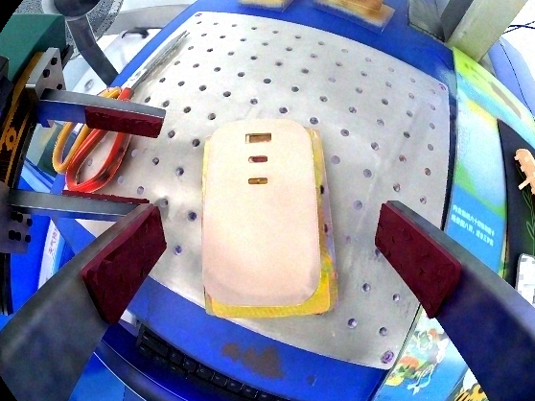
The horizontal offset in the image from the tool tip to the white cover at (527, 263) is 25.1 centimetres right.
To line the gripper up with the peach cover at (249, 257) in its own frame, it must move 2.0 centimetres down.
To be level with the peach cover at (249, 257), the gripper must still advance 1.2 centimetres.
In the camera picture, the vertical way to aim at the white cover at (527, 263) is down.
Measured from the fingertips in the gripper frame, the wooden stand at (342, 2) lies 9.1 centimetres right, 20.2 centimetres up and 20.3 centimetres forward.
